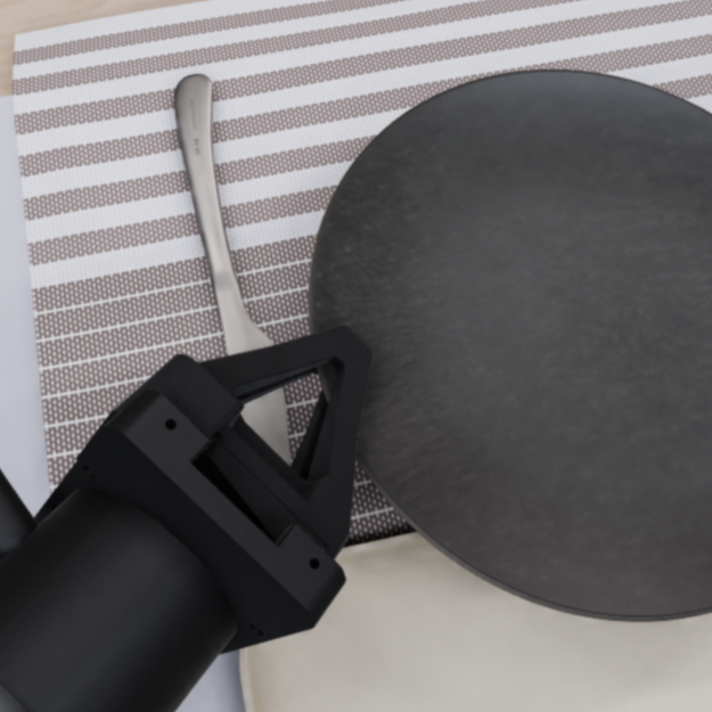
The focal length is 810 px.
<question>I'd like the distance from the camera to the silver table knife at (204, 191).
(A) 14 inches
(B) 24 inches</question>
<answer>(A)</answer>
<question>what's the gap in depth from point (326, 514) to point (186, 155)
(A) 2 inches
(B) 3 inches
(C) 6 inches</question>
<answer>(C)</answer>
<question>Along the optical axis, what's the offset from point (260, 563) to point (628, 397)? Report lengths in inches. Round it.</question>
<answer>5 inches</answer>
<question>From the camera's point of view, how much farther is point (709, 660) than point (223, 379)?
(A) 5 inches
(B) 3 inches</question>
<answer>(B)</answer>
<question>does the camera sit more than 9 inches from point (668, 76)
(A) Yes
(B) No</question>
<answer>(A)</answer>
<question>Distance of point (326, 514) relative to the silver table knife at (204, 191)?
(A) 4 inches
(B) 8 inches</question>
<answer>(B)</answer>
